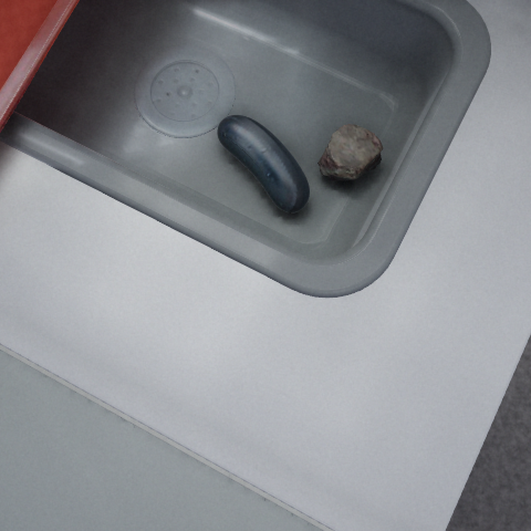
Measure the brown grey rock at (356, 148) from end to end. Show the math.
Actual size ≈ 3.2 cm
Opposite edges: (340, 180), (366, 129)
Apparent size = √((366 - 340)² + (180 - 129)²) = 57 px
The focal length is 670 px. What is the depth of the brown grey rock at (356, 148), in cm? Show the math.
Distance = focal length · actual size / apparent size = 670 · 3.2 / 57 = 37.6 cm
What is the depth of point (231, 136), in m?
0.377
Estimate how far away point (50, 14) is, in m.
0.330
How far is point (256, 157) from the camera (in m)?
0.373
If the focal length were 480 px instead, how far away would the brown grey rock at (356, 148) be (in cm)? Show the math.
Distance = focal length · actual size / apparent size = 480 · 3.2 / 57 = 26.9 cm
